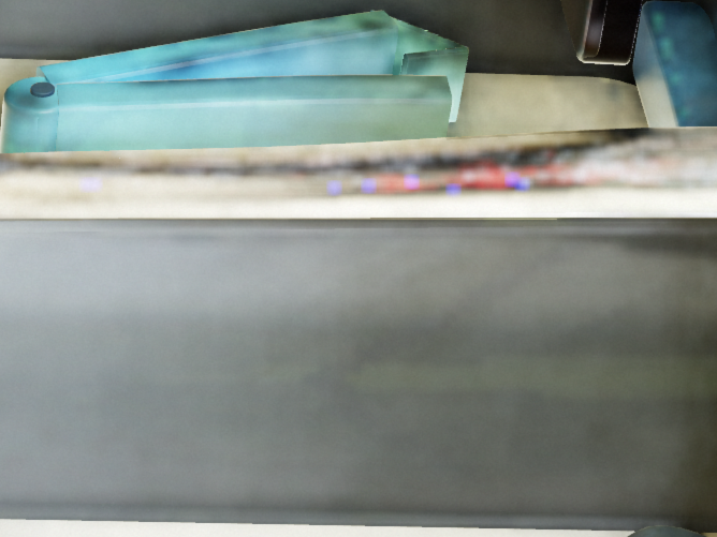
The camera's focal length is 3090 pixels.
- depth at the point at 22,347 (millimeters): 373
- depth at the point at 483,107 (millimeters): 462
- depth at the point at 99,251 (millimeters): 368
